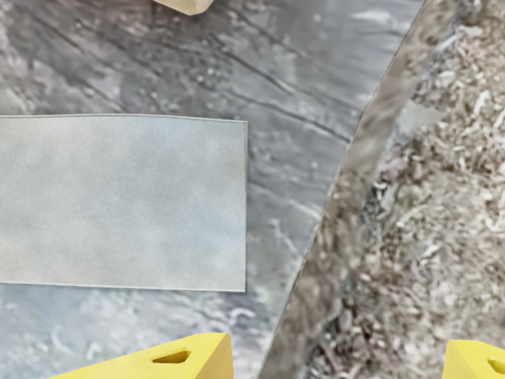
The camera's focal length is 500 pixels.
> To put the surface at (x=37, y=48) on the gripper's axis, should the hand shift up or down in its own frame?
Up
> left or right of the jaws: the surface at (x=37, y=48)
Left
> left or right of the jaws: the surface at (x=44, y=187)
Left
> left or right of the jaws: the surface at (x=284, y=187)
Left
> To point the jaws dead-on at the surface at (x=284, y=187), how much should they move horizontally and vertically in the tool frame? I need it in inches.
0.8 in left, then 0.8 in down
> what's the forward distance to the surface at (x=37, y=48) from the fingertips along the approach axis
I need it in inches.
5.1 in
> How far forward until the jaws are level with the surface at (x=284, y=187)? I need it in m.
0.108 m
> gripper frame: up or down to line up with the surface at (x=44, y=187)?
Down
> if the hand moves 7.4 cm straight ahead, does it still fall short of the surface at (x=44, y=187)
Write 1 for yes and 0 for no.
1
